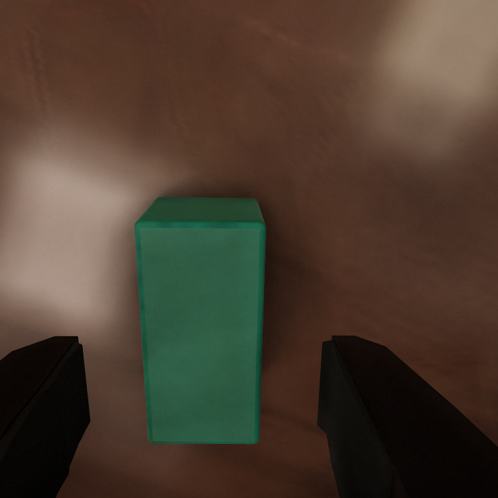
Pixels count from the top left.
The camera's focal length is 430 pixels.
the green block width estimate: 0.029 m
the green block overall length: 0.064 m
